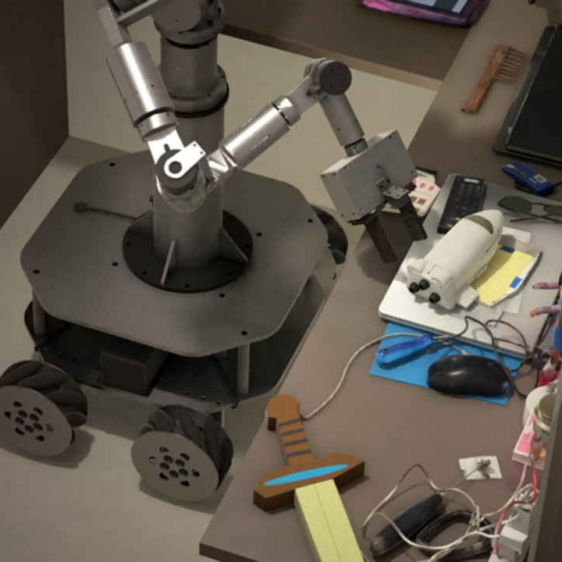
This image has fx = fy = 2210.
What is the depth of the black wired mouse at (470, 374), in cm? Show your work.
True size: about 12.3 cm
Edges: (427, 372), (508, 377)
Apparent size = sqrt((508 - 427)^2 + (377 - 372)^2) = 81 px
Distance = focal length * true size / apparent size = 2210 * 12.3 / 81 = 335.6 cm
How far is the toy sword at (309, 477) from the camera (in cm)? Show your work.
True size: about 14.5 cm
Edges: (260, 477), (358, 478)
Apparent size = sqrt((358 - 260)^2 + (478 - 477)^2) = 98 px
Distance = focal length * true size / apparent size = 2210 * 14.5 / 98 = 327.0 cm
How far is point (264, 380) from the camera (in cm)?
421.9
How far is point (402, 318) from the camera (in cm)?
341.0
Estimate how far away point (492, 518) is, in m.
3.151
